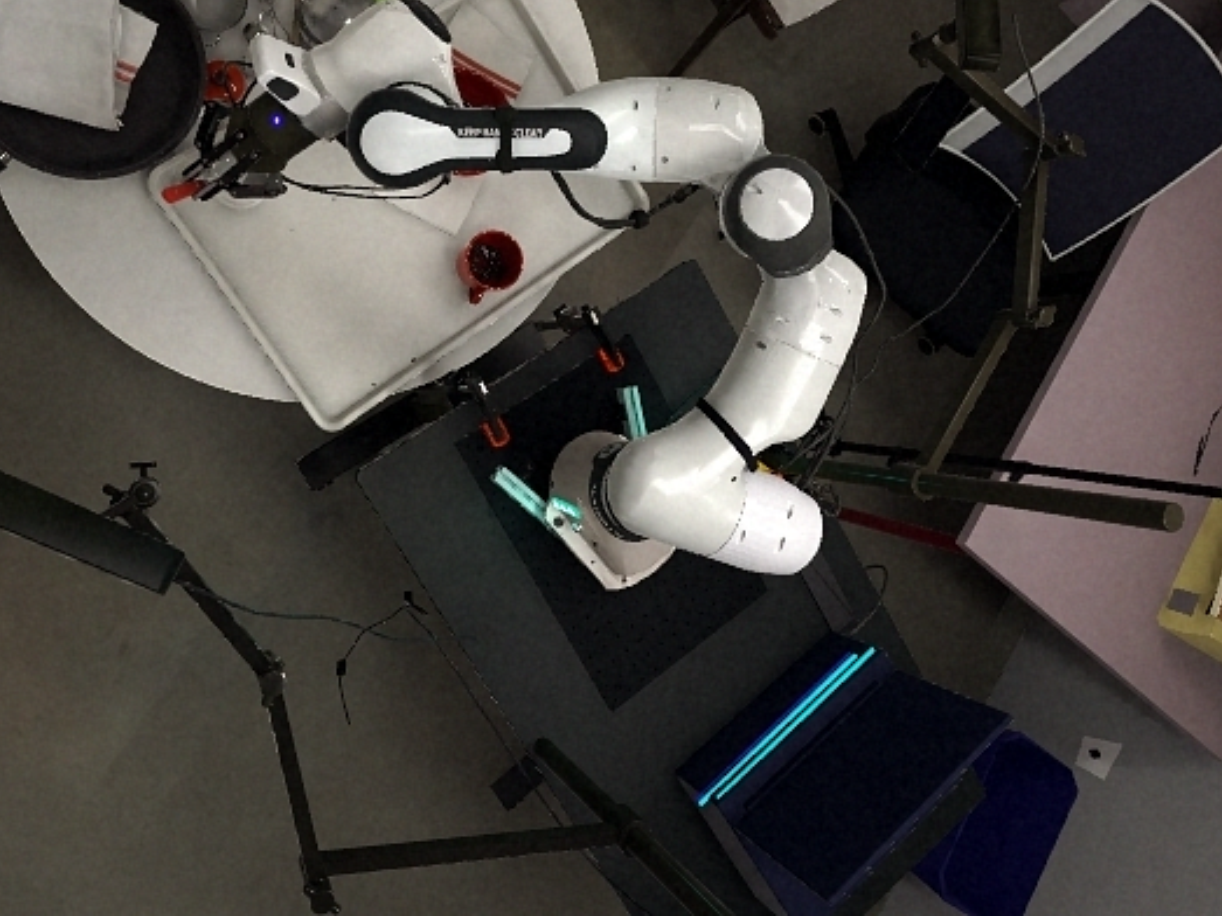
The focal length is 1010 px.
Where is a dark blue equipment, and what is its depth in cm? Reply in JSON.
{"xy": [877, 755], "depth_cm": 132.7}
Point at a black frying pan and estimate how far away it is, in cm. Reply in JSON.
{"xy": [160, 118], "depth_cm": 142.4}
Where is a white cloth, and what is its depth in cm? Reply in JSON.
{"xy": [54, 19], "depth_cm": 129.5}
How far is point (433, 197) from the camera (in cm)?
155.8
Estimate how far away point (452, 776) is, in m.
2.29
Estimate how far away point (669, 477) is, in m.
1.03
